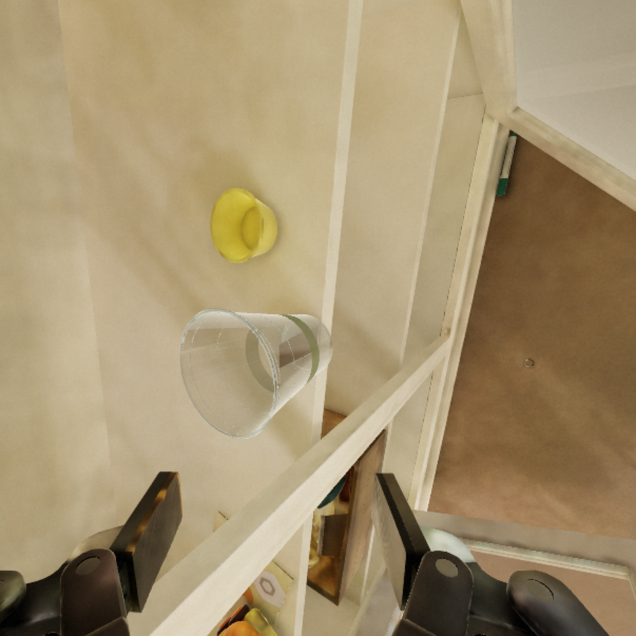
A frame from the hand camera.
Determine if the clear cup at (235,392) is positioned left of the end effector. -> yes
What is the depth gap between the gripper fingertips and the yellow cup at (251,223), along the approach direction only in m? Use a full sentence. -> To be level with the yellow cup at (251,223), the gripper must still advance 0.207 m.
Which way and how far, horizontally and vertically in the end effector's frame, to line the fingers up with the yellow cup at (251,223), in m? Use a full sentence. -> The alignment correction needed for the yellow cup at (251,223) in the gripper's frame is 0.032 m left and 0.124 m up.
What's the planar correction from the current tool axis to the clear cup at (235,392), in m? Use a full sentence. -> To line the gripper up with the clear cup at (235,392) in its own frame, it should move 0.040 m left and 0.014 m down.
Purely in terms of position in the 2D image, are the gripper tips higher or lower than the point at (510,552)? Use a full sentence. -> The gripper tips are higher in the 2D image.
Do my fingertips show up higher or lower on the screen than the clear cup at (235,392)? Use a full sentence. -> In the picture, the fingertips appear lower than the clear cup at (235,392).
